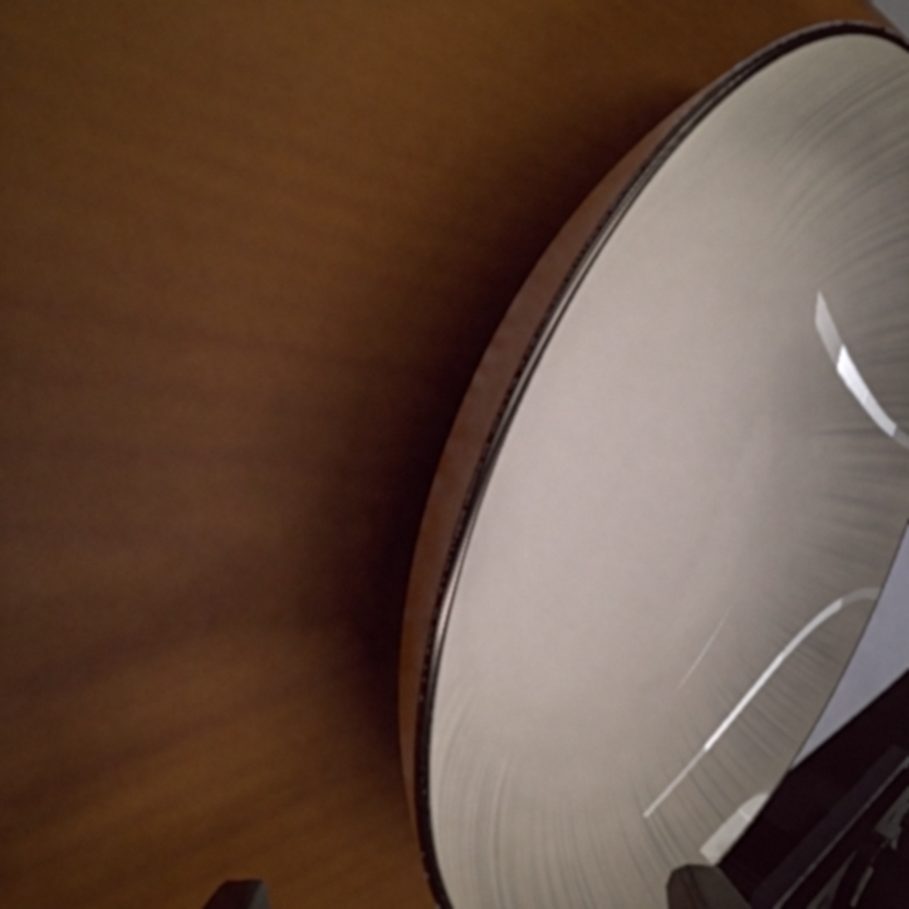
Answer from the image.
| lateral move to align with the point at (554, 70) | right by 0.014 meters |
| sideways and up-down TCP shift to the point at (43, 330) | left by 0.044 meters; up by 0.064 meters |
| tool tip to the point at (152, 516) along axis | 0.022 meters |
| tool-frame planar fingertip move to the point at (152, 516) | left by 0.038 meters; up by 0.040 meters |
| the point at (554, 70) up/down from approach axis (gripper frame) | up by 0.089 meters |
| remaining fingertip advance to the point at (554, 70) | 0.069 meters |
